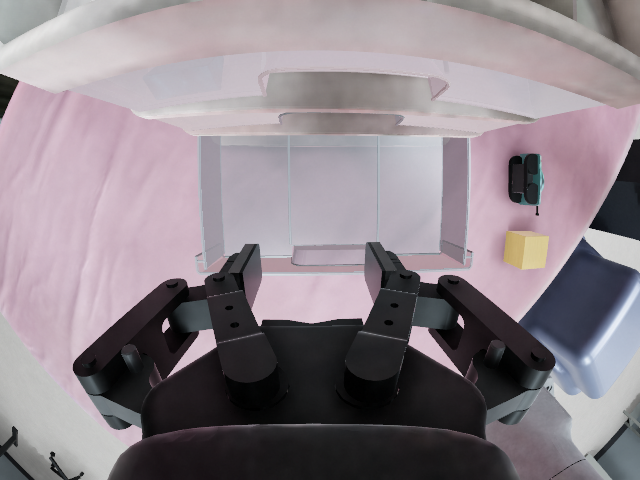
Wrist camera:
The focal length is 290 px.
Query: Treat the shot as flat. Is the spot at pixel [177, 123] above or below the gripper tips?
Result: above
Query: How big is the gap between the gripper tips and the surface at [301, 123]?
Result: 8.8 centimeters
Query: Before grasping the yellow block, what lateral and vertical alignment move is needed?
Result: 19.9 centimeters right; 3.3 centimeters down
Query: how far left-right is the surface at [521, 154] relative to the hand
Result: 21.1 centimeters right
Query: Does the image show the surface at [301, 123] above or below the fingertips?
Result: above
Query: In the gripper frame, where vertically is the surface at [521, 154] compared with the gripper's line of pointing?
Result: 6.2 centimeters up
